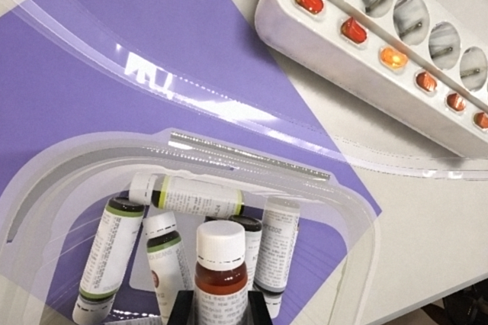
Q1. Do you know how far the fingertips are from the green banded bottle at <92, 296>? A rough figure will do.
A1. My estimate: 8 cm.

